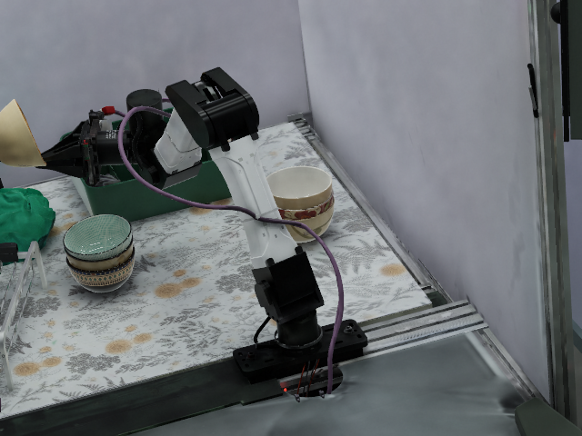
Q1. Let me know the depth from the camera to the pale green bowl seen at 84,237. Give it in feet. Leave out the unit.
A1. 12.1

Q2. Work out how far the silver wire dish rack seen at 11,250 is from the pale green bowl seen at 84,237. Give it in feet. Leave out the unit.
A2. 0.4

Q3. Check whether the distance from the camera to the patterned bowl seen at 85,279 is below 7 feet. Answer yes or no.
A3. no

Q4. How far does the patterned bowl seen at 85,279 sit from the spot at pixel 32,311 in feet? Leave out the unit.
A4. 0.3

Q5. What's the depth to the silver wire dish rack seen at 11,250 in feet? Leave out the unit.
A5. 12.0

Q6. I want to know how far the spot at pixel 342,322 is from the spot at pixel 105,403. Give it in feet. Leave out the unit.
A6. 1.3

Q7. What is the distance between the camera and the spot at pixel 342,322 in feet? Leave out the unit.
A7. 11.4

